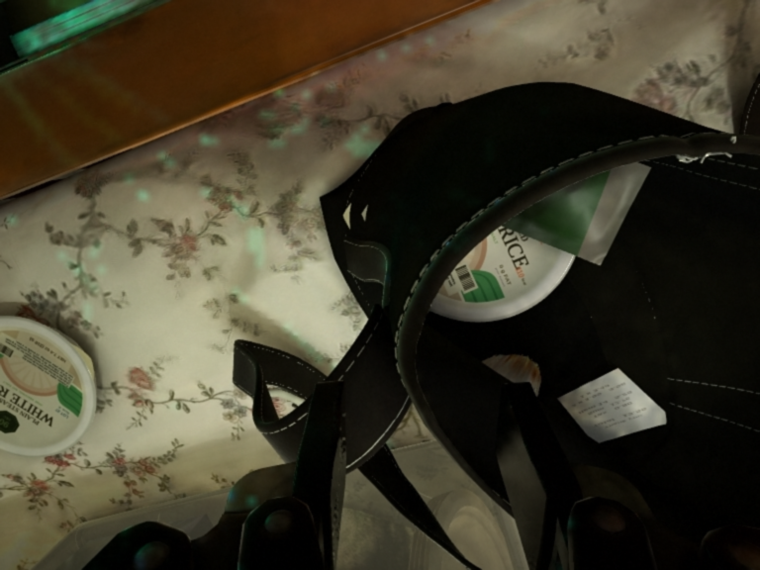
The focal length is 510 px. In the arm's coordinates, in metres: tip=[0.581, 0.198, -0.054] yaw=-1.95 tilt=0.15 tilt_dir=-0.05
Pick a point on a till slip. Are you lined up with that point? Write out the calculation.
Till slip: pixel (622, 399)
Spot straight below the gripper: (418, 387)
Gap right in the image ≈ 0.188 m
Gap up in the image ≈ -0.148 m
Image right, in the arm's axes = (cos(yaw), sin(yaw)) = (cos(-1.95), sin(-1.95)) = (-0.370, -0.929)
Image up, in the arm's axes = (-sin(yaw), cos(yaw)) = (0.929, -0.370)
Move = gap right * image right + gap up * image up = 0.188 * (-0.370, -0.929) + (-0.148) * (0.929, -0.370) = (-0.207, -0.120) m
Goal = tip + move = (0.581, 0.198) + (-0.207, -0.120) = (0.374, 0.078) m
Length of the move = sqrt((-0.207)^2 + (-0.120)^2) = 0.239 m
Lined up (within 0.02 m)? 0.239 >= 0.02, so no
